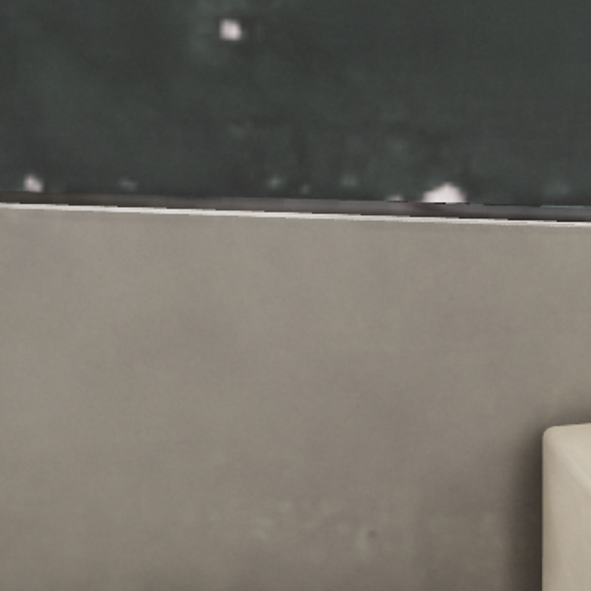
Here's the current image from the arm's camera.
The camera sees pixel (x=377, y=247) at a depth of 0.12m.
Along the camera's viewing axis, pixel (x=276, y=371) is 0.13m out.
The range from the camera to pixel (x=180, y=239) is 0.12m.
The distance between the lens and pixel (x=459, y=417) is 0.13m.
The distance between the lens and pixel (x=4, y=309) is 0.12m.
